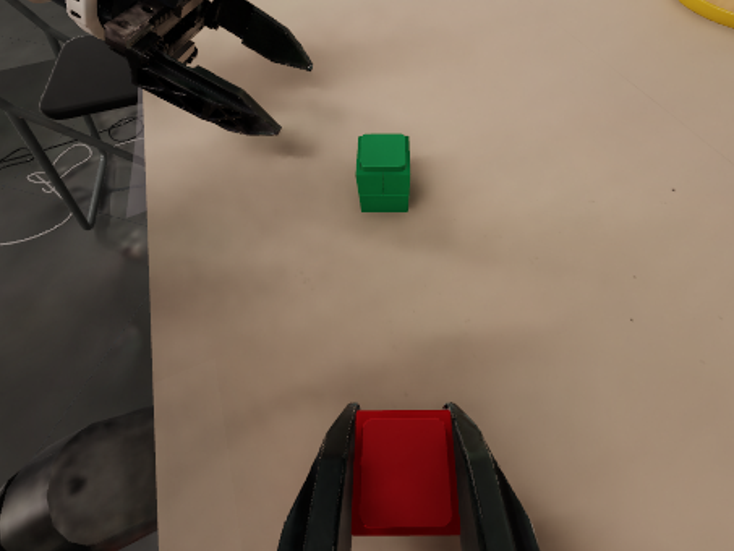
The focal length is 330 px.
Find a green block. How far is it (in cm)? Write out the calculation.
Location: (389, 193)
Edges: (382, 132), (382, 212)
Apparent size = 212 - 132 = 80 px
Physical size ≈ 5.1 cm
Distance = focal length · physical size / apparent size = 330 · 5.1 / 80 = 21.0 cm
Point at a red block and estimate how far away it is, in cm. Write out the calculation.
Location: (418, 448)
Edges: (353, 473), (455, 473)
Apparent size = 455 - 353 = 102 px
Physical size ≈ 3.2 cm
Distance = focal length · physical size / apparent size = 330 · 3.2 / 102 = 10.4 cm
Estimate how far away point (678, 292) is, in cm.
19.4
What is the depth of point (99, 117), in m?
1.458
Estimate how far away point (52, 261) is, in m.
1.096
